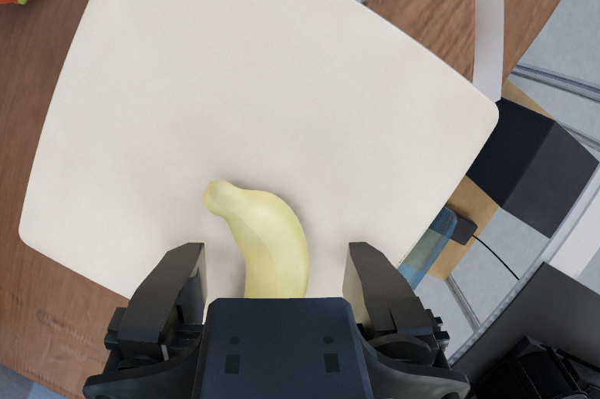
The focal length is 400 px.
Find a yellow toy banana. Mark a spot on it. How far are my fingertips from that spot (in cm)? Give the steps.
Where the fingertips would meet: pixel (275, 266), depth ≈ 14.7 cm
Yellow toy banana: pixel (261, 212), depth ≈ 12.8 cm
Forward = object depth - fingertip depth = 12.8 - 14.7 = -1.9 cm
Right of the fingertips ≈ -0.5 cm
Down from the fingertips ≈ -2.2 cm
Distance = √(forward² + right² + down²) = √((-1.9)² + (-0.5)² + (-2.2)²) = 2.9 cm
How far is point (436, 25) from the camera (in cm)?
21.6
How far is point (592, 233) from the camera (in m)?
0.244
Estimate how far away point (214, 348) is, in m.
0.063
